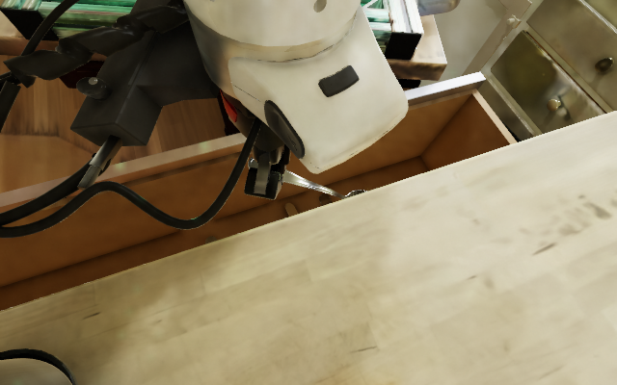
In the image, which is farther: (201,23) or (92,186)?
(92,186)

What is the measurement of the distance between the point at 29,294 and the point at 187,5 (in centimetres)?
54.8

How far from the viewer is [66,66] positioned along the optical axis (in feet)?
0.466

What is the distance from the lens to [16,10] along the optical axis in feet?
1.111

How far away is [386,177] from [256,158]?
1.314 ft

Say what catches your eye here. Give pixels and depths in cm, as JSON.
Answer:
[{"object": "silver spoon", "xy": [294, 177], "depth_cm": 36.5}]

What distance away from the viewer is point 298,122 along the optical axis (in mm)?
137

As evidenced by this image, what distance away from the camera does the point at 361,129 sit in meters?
0.145

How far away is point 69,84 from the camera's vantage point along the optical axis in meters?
0.458

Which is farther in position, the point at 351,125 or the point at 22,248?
the point at 22,248

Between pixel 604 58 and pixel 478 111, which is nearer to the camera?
pixel 478 111

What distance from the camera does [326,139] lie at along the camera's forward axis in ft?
0.458

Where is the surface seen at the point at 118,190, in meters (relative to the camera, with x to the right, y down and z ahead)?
(-0.100, -0.001, 0.155)

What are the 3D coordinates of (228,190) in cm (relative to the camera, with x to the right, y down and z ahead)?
(-4.5, -0.1, 16.5)

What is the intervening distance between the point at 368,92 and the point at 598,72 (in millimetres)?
893

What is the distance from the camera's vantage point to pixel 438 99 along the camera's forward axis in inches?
17.42

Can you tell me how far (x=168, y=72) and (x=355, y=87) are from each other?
10.8 centimetres

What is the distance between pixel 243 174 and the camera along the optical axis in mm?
419
